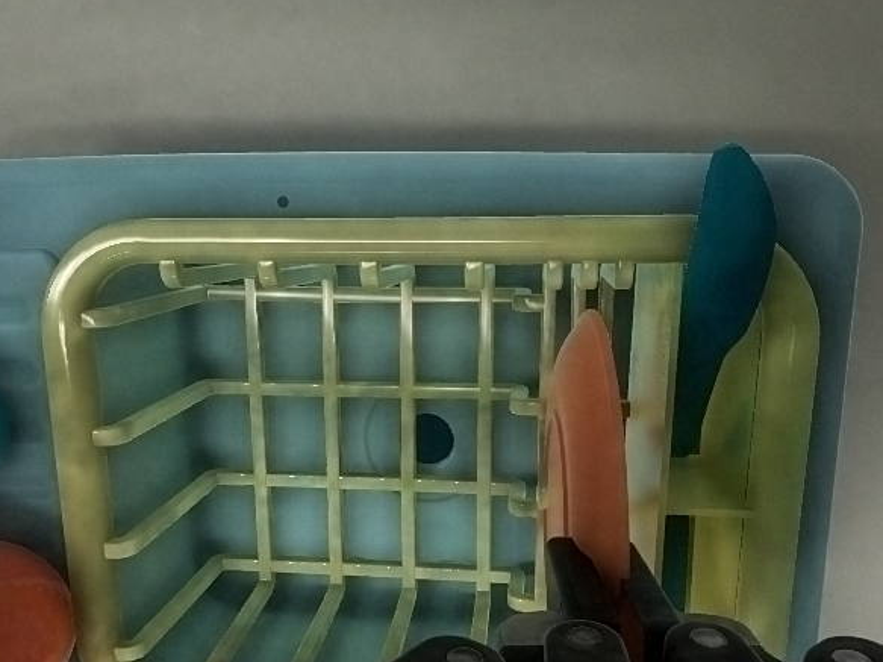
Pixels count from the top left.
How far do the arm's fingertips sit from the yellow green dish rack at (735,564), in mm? 61 mm
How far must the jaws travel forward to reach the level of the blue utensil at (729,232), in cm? 1.8 cm
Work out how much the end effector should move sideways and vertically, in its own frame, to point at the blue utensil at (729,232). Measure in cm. Right: 3.0 cm, then up: 6.9 cm
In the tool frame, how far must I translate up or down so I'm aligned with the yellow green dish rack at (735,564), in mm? Down: 14 mm
